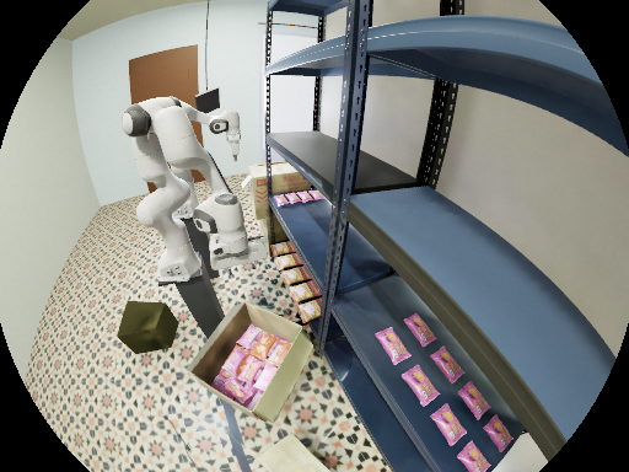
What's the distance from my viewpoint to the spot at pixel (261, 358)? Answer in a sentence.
The distance between the lens and the spot at pixel (261, 358) is 953 millimetres.
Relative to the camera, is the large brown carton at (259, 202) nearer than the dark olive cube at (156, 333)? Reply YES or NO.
NO.
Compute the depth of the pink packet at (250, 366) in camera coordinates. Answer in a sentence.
The pink packet at (250, 366) is at a depth of 892 millimetres.
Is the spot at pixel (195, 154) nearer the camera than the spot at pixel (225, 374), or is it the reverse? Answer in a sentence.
Of the two, the spot at pixel (195, 154) and the spot at pixel (225, 374), the one nearest the camera is the spot at pixel (195, 154).
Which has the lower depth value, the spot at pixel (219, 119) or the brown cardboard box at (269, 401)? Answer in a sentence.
Between the brown cardboard box at (269, 401) and the spot at pixel (219, 119), the nearer to the camera turns out to be the brown cardboard box at (269, 401).
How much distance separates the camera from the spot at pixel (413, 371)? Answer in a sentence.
The spot at pixel (413, 371) has a depth from the camera of 567 millimetres.
